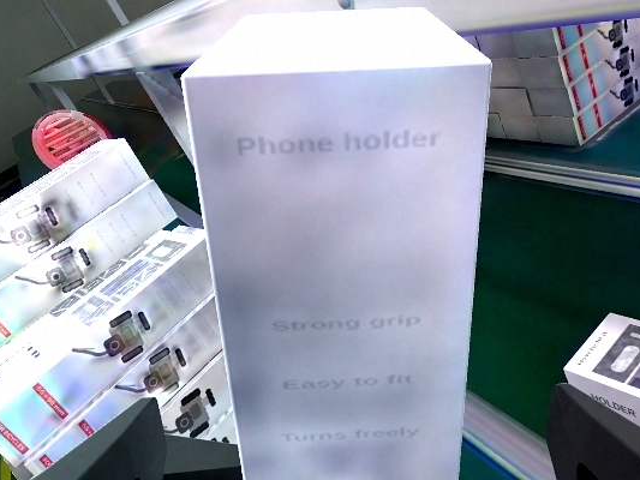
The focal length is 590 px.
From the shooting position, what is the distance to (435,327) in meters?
0.096

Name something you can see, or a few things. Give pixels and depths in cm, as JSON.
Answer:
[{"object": "white box", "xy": [332, 391], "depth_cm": 10.2}]

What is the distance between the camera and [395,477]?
0.366 feet

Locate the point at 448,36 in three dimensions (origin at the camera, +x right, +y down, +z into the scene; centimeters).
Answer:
(2.1, -3.3, 9.5)

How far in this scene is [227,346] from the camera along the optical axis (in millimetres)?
97

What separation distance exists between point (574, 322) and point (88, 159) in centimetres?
44.2

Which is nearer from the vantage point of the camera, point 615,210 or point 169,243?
point 169,243

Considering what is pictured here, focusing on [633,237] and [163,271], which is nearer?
[163,271]

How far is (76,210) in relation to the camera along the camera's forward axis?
49.7 cm

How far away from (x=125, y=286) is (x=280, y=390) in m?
0.387

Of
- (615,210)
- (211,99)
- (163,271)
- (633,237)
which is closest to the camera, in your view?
(211,99)

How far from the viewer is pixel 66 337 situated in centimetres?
42.9

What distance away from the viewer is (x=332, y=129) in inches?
3.18

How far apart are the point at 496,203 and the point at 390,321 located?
26.43 inches

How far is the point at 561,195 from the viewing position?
68.2 centimetres

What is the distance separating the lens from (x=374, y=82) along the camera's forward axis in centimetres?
7.8

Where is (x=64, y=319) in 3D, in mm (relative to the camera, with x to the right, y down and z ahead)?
(-196, 61, 460)

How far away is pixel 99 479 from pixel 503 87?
0.796 metres
